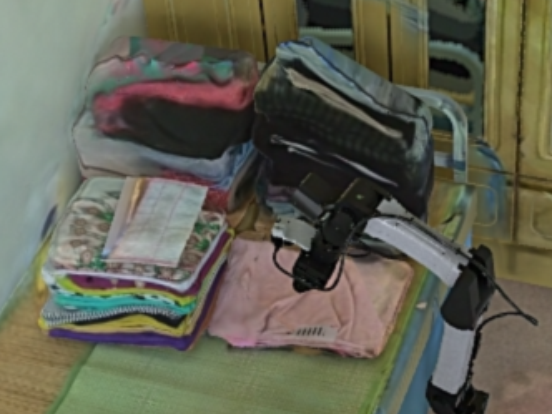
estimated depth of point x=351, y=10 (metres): 3.22
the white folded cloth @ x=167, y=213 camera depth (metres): 2.95
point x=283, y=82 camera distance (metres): 3.09
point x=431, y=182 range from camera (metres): 3.18
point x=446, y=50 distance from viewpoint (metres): 3.20
